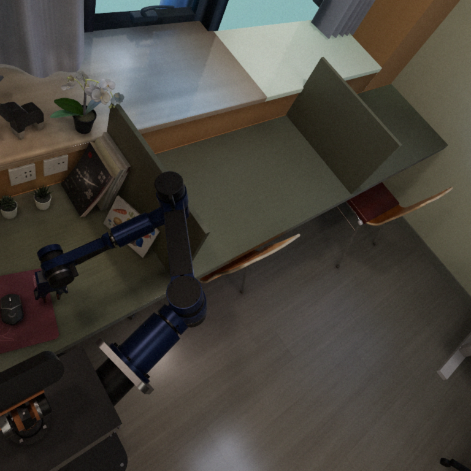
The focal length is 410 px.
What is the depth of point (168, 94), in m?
1.795
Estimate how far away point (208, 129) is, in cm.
197.0
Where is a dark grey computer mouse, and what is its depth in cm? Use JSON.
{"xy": [10, 304], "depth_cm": 130.9}
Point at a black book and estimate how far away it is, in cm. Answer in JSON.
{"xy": [83, 194], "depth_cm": 155.9}
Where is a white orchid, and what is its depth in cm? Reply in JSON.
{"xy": [78, 110], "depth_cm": 145.2}
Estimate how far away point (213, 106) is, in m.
1.859
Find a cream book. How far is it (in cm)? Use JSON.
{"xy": [111, 159], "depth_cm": 147.9}
